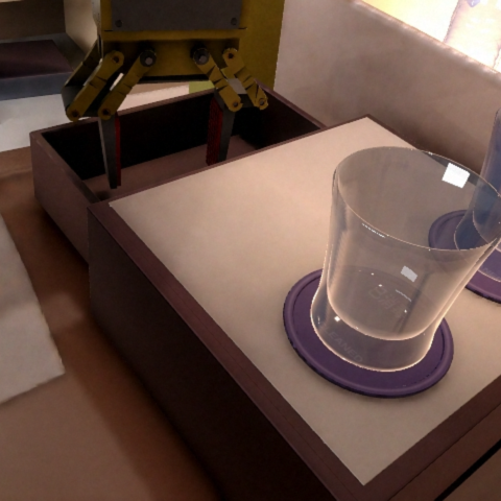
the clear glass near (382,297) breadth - 64 mm
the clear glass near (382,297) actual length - 106 mm
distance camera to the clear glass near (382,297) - 254 mm
